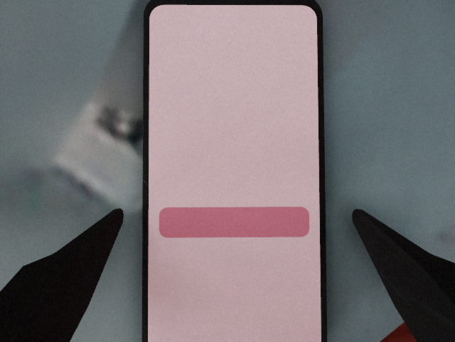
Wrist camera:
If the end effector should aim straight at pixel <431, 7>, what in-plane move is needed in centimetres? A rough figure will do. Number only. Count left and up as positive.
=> [-10, 8]
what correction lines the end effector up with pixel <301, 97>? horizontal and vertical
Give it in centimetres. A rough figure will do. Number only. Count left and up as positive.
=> [-3, 4]
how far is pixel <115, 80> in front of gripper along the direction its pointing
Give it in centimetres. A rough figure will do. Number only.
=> 3
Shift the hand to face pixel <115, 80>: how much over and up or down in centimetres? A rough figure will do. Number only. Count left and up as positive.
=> [6, 5]
